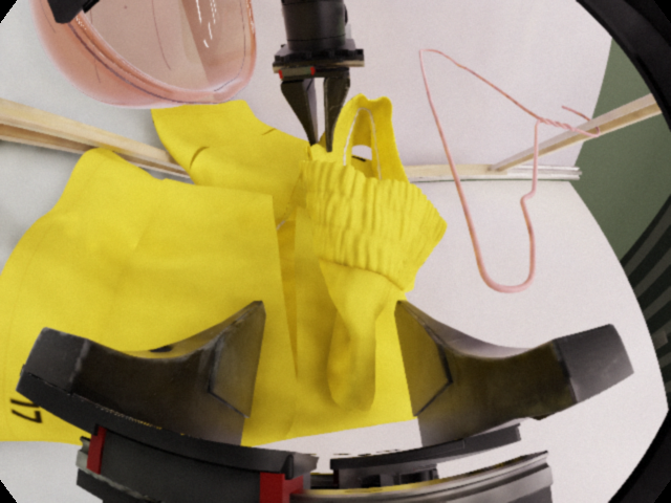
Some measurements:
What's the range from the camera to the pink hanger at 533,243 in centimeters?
about 13.9 cm

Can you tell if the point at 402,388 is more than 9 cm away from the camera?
yes

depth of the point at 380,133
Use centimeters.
about 37.1 cm

